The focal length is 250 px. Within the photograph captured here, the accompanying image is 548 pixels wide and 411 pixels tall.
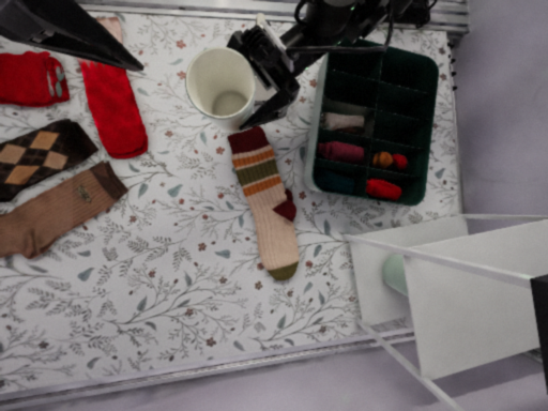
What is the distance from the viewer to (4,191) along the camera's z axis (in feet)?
1.464

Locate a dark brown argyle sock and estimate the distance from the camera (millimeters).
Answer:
(29,166), 457 millimeters

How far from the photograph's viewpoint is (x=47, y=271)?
1.527ft

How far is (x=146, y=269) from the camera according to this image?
1.618 feet

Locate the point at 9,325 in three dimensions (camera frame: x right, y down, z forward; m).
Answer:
(-0.479, 0.218, 0.454)

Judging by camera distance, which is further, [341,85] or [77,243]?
[341,85]

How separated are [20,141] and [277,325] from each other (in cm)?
60.1

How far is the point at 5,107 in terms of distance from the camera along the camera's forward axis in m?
0.459

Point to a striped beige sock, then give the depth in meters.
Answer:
(259, 160), 0.523 meters

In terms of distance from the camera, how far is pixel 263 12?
1.795ft

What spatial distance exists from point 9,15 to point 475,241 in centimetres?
54.1

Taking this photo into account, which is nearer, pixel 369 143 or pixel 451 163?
pixel 369 143

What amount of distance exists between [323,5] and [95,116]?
43.7cm

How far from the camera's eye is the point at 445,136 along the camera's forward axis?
0.609 meters

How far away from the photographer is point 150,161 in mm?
498

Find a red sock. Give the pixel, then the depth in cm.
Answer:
(116, 117), 48.0 cm

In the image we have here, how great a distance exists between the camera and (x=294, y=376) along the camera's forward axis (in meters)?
0.518

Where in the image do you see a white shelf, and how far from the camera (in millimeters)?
(503,294), 386 millimeters

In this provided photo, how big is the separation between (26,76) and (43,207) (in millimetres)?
237

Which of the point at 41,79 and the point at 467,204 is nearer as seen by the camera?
the point at 41,79

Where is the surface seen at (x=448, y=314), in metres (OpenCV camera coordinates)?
(0.257, 0.160, 0.370)
